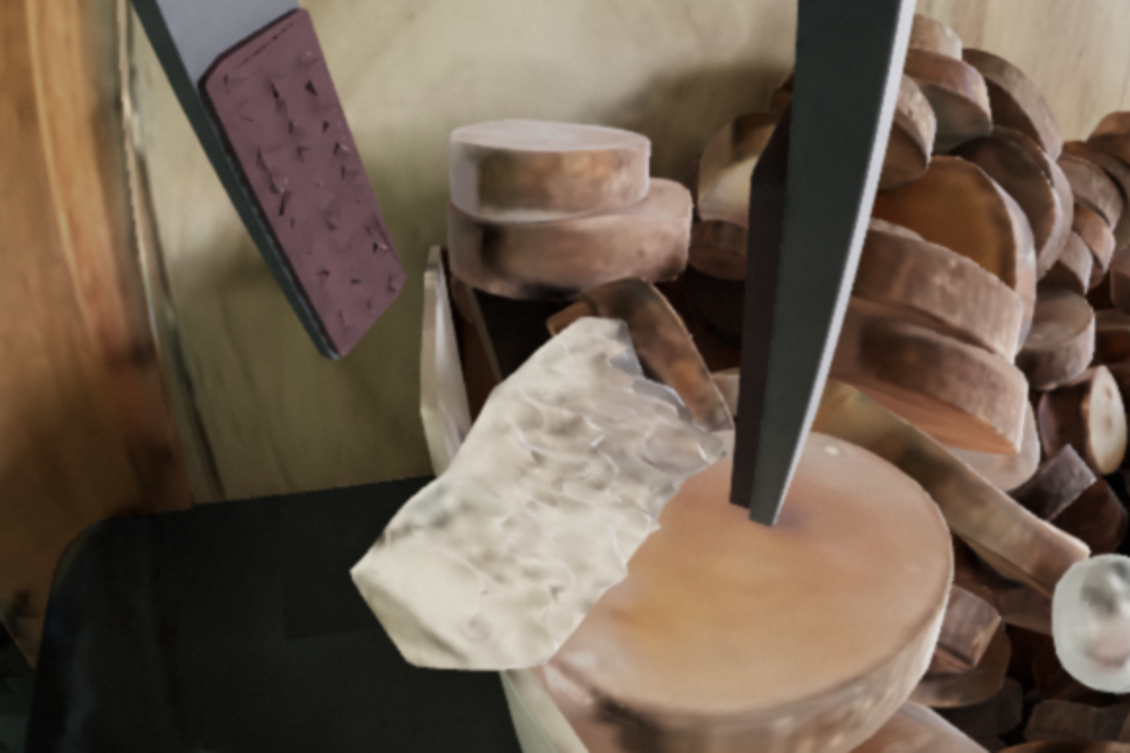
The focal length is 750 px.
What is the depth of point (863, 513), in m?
0.133
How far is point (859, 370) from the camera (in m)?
0.187
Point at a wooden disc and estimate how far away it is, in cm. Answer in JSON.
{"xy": [597, 165], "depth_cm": 19.9}
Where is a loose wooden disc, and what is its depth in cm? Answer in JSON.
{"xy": [532, 276], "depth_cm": 20.4}
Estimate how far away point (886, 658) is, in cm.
10.1
